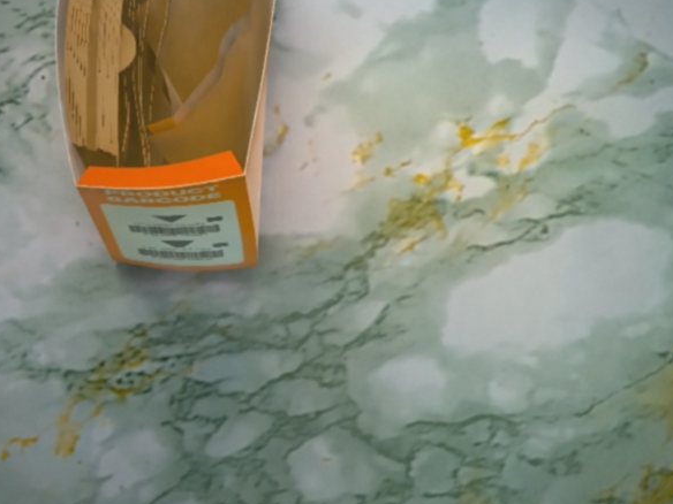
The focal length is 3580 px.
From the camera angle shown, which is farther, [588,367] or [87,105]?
[588,367]

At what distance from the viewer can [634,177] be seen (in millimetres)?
1231

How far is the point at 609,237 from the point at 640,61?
0.209 ft

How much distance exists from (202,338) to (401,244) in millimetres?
76

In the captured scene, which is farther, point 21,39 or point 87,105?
point 21,39

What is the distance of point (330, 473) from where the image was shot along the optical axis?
1.201 m

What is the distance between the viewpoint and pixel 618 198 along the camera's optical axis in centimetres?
122.9

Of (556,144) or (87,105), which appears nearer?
(87,105)

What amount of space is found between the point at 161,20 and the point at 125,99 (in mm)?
32

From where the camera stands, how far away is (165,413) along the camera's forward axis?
1.201m

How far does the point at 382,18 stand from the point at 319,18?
22mm

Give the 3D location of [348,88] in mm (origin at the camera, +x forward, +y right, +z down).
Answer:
(1230, 4, -56)

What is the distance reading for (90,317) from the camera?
1206mm

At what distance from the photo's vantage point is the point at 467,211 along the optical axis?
1224 mm

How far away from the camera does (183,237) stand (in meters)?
1.163

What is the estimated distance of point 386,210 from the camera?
1222 millimetres

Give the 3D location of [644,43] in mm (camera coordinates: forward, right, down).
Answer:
(1241, 107, -72)

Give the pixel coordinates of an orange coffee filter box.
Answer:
(216, 196)
